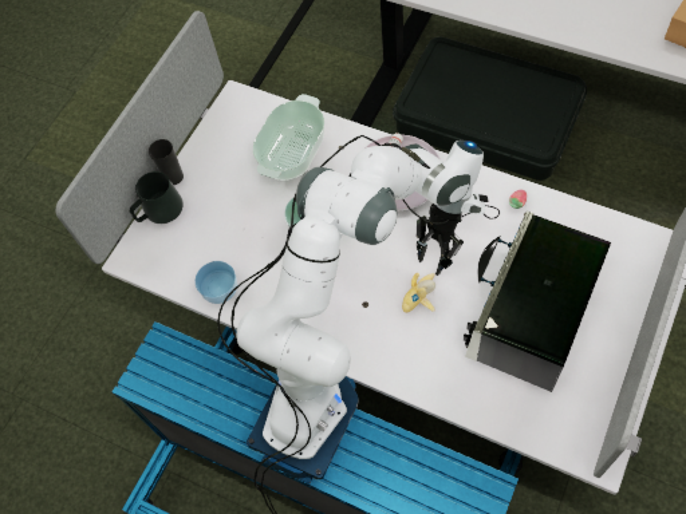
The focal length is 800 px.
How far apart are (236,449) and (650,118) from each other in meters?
2.092

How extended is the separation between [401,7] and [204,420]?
1.792 m

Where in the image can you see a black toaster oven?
(508, 329)

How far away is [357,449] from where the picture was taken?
80.12 inches

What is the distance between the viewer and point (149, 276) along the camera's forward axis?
7.608 feet

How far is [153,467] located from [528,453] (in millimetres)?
1209

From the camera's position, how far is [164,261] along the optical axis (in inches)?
92.04

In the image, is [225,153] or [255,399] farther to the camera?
[225,153]

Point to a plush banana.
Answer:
(420, 295)

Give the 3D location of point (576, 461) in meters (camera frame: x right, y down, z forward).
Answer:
(0.575, 0.502, 1.977)

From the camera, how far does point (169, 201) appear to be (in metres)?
2.328

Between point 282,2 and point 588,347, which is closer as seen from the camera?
point 588,347

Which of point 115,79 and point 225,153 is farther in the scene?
point 115,79

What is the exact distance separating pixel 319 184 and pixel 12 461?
1738 millimetres

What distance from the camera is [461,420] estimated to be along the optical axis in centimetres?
204.7

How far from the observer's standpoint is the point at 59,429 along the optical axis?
2.734 m

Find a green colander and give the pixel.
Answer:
[288, 119]

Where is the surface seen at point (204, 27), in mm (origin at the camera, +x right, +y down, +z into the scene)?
(-416, -689, 2410)

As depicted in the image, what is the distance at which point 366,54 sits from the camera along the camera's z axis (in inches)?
133.99

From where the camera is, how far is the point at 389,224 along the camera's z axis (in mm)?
1559
